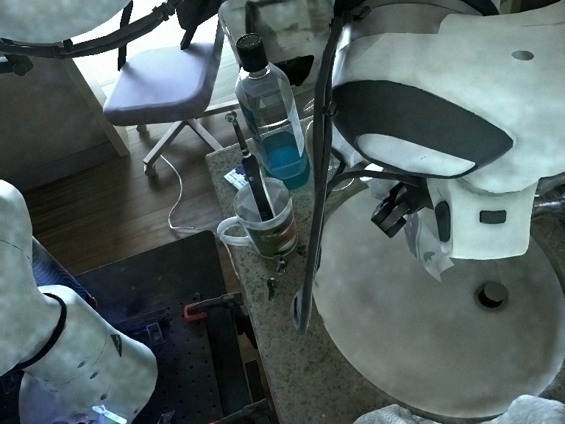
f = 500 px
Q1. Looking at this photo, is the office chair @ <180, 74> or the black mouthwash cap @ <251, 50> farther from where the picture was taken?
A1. the office chair

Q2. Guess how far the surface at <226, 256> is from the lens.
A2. around 188.1 cm

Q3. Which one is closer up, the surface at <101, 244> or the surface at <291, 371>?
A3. the surface at <291, 371>

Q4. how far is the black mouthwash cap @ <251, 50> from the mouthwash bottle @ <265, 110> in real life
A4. around 9.0 cm

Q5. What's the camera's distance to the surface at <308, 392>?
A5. around 65.9 cm

